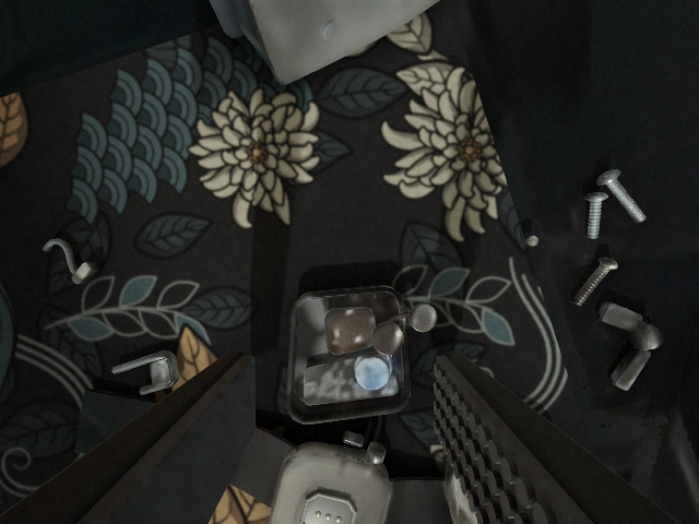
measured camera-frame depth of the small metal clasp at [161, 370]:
10 cm
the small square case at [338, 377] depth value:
9 cm
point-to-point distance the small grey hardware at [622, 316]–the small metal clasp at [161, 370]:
14 cm
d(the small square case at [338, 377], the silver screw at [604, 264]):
9 cm
